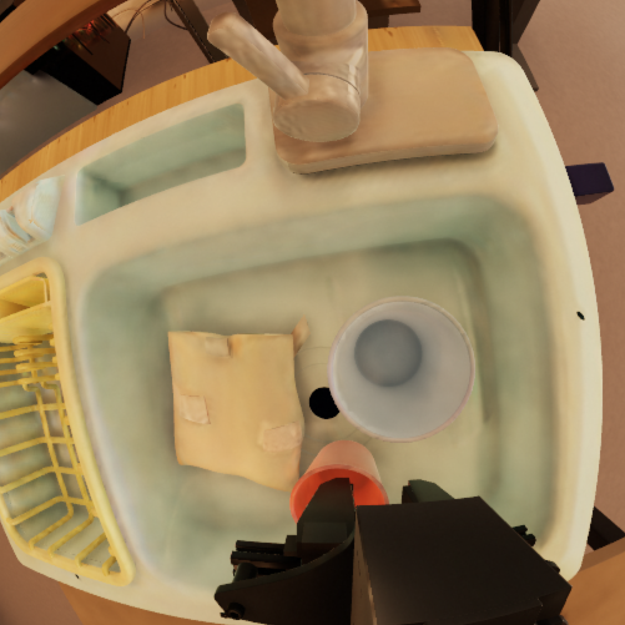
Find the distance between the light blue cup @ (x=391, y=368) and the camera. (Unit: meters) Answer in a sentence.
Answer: In camera coordinates, the light blue cup @ (x=391, y=368) has a depth of 0.178 m.
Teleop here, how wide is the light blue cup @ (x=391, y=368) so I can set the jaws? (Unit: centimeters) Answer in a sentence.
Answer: The true width of the light blue cup @ (x=391, y=368) is 5.0 cm.
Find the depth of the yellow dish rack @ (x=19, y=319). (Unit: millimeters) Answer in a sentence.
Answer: Relative to the camera, the yellow dish rack @ (x=19, y=319) sits at a depth of 138 mm.
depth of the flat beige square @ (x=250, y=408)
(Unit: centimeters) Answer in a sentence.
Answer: Measured from the camera, the flat beige square @ (x=250, y=408) is 16.9 cm away.
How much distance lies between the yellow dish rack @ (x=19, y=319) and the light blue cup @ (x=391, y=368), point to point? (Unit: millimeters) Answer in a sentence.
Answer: The distance from the yellow dish rack @ (x=19, y=319) to the light blue cup @ (x=391, y=368) is 209 mm.
